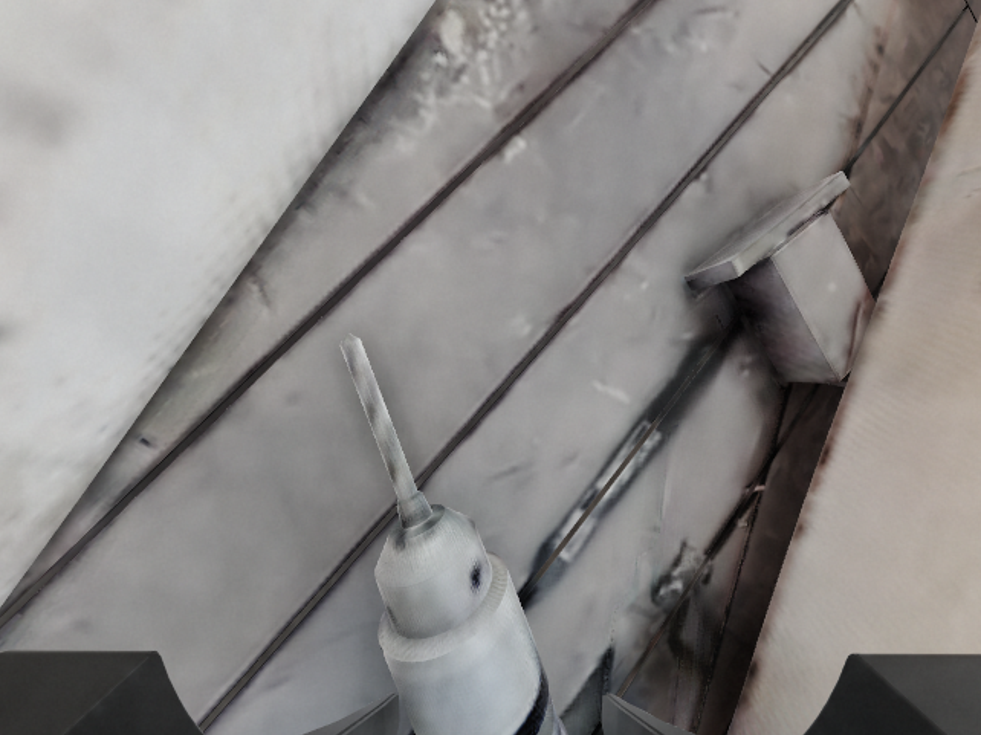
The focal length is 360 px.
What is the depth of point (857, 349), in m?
0.166
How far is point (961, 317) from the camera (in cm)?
13.6
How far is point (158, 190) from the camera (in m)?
0.081
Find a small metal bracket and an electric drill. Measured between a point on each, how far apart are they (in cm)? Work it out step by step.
Small metal bracket: at (816, 271), depth ≈ 16.2 cm
Electric drill: at (448, 637), depth ≈ 9.4 cm
Offset in the image plane ≈ 19.5 cm
Depth offset = 16.2 - 9.4 = 6.8 cm
Total distance = √(offset in the image plane² + depth offset²) = √(19.5² + 6.8²) = 20.7 cm
